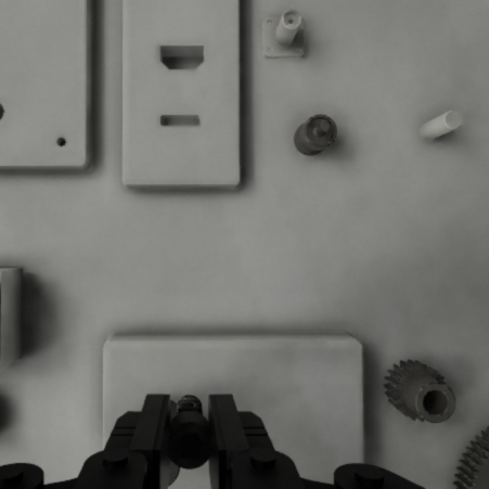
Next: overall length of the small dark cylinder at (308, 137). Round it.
2 cm
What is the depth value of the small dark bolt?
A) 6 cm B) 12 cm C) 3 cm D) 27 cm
B
